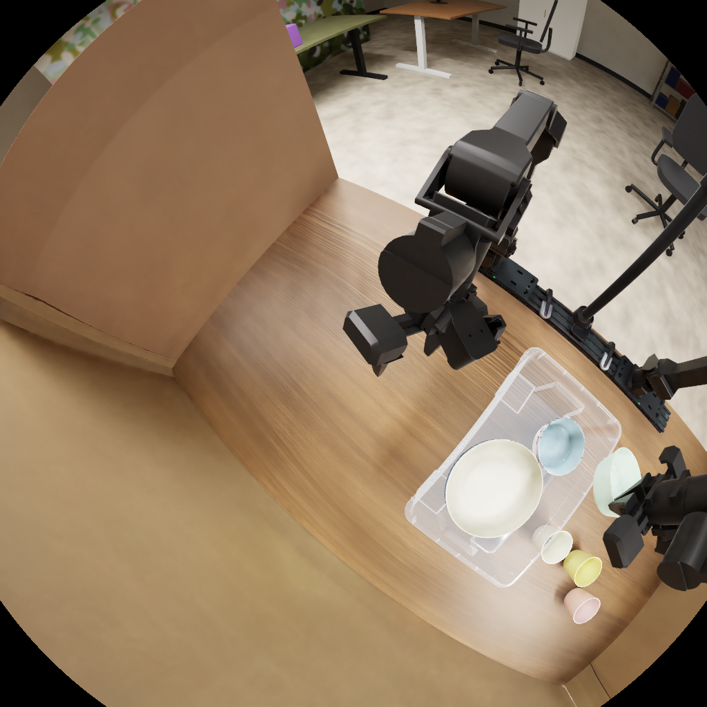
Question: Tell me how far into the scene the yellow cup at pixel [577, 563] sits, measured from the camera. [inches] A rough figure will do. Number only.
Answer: 16

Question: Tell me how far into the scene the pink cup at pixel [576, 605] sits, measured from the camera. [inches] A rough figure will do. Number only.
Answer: 14

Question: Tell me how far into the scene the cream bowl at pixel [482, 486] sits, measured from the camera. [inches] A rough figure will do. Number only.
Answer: 21

